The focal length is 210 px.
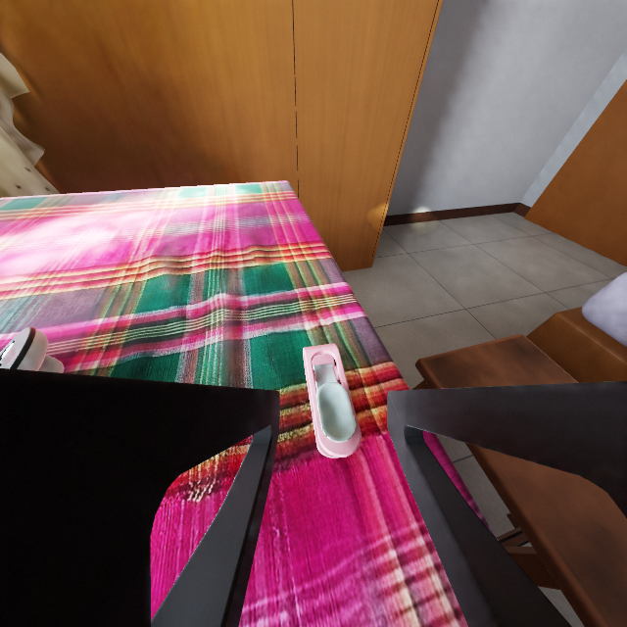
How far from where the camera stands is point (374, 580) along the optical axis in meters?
0.07

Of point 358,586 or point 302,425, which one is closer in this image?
point 358,586

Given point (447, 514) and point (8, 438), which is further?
point (447, 514)

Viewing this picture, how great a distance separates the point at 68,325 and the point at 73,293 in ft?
0.12

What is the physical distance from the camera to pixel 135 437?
0.060ft

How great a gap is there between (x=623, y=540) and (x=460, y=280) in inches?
52.70

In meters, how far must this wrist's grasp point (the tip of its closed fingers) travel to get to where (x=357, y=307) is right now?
0.09

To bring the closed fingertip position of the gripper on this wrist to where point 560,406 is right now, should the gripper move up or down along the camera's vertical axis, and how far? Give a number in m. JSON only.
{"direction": "up", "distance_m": 0.025}

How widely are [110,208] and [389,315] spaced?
1.14m

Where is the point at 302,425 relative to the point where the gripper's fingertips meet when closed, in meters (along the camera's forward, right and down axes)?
(0.023, -0.013, 0.018)

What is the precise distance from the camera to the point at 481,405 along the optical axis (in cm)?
3.7

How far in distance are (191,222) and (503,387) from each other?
0.968 feet

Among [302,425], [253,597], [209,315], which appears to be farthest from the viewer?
[209,315]

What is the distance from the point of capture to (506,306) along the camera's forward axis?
4.073 ft

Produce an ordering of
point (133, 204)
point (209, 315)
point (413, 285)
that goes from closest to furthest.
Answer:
point (209, 315) → point (133, 204) → point (413, 285)

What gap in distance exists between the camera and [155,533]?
0.255 feet

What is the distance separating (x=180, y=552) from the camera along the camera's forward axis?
2.95 inches

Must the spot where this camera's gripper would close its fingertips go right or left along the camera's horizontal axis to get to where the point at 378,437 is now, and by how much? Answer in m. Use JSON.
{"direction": "right", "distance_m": 0.023}

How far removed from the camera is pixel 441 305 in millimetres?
1236

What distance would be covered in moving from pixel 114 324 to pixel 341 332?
0.15 metres

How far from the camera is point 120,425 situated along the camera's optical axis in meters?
0.02

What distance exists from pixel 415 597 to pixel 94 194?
48.3 centimetres

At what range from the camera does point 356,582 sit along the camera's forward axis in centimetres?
7.1

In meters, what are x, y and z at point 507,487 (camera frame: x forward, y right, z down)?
(0.326, 0.297, 0.266)

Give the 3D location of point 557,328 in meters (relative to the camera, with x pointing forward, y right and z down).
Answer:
(0.799, 0.917, 0.057)

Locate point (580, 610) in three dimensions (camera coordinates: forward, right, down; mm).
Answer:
(258, 323, 359)

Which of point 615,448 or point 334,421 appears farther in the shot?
point 334,421
